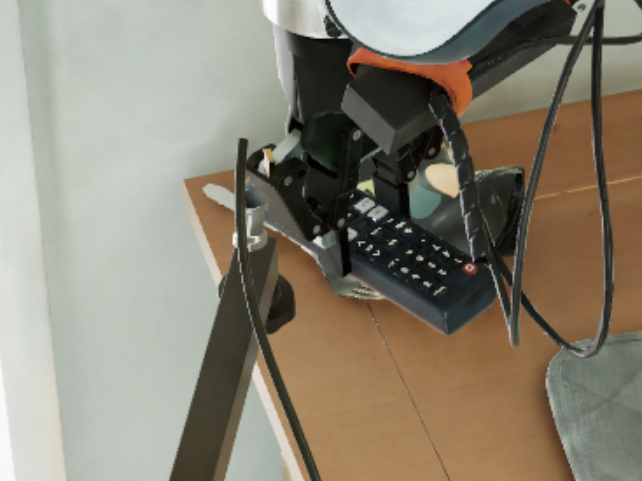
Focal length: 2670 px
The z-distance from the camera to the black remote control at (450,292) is 1.5 metres.
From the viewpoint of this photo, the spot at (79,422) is 1.9 metres away.
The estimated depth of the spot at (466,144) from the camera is 1.3 metres.
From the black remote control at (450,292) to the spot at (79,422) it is 0.5 metres.
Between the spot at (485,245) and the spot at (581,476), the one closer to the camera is the spot at (485,245).
